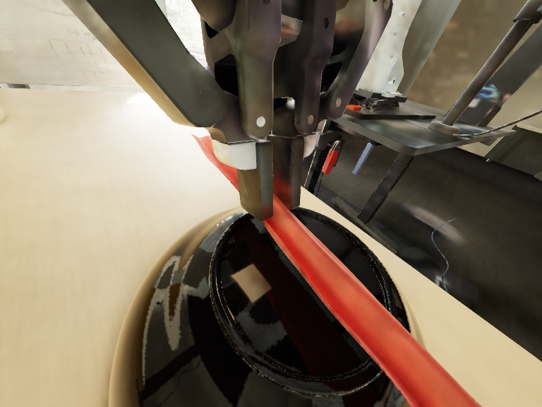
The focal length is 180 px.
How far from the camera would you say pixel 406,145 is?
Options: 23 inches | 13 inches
13 inches
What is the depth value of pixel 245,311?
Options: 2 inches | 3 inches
3 inches
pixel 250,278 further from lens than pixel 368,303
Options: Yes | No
Yes
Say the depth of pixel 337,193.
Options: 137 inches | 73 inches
73 inches
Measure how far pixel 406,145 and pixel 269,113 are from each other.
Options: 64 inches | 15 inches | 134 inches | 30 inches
15 inches
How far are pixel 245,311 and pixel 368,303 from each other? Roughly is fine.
2 inches
